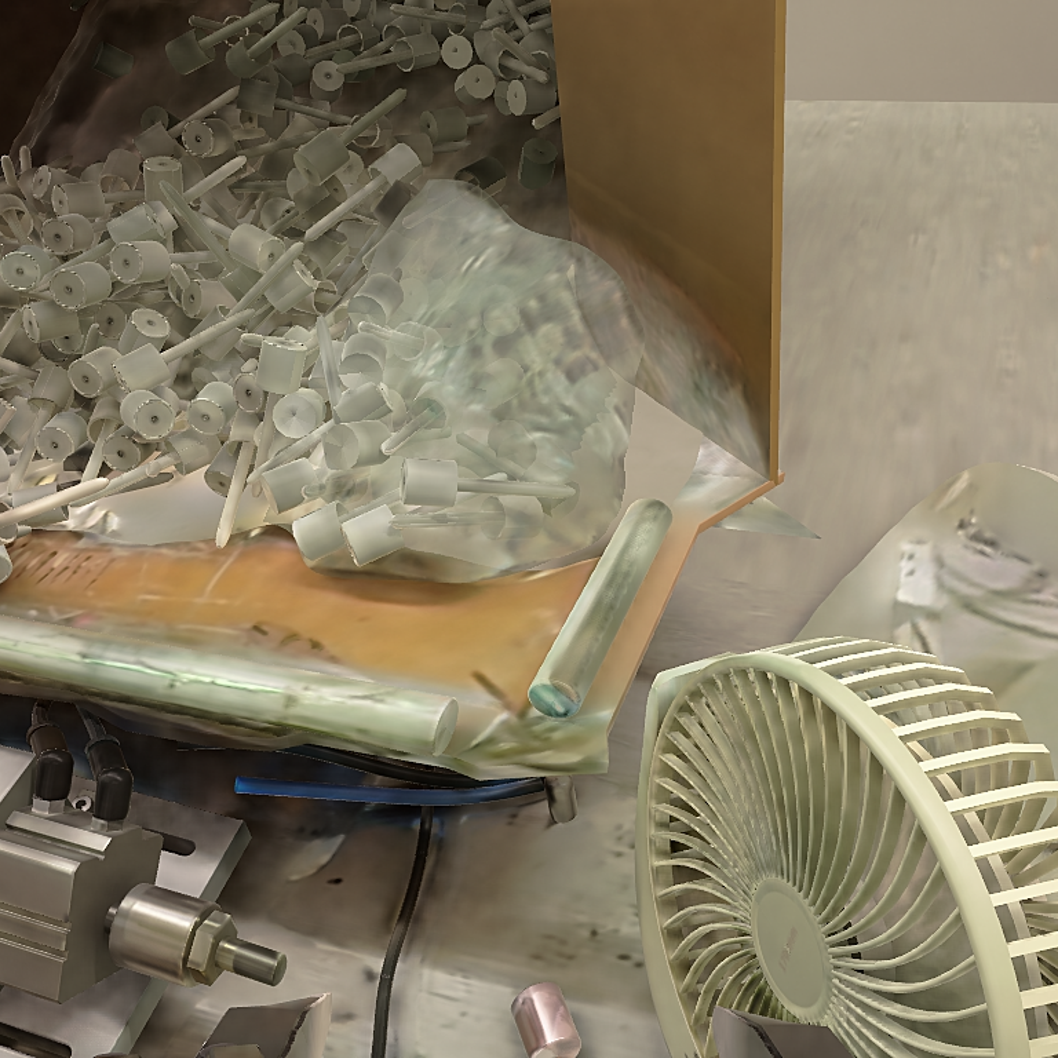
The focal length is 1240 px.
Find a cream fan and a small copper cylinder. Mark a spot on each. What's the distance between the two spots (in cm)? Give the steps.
Cream fan: pixel (791, 885), depth ≈ 34.0 cm
Small copper cylinder: pixel (537, 1007), depth ≈ 46.4 cm
Difference in the image plane ≈ 10.9 cm
Depth difference = 46.4 - 34.0 = 12.4 cm
Distance = sqrt(difference in the image plane^2 + depth difference^2) = sqrt(10.9^2 + 12.4^2) = 16.5 cm
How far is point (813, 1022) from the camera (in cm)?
33.9
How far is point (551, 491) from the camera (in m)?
0.525
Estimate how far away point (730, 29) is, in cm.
48.0
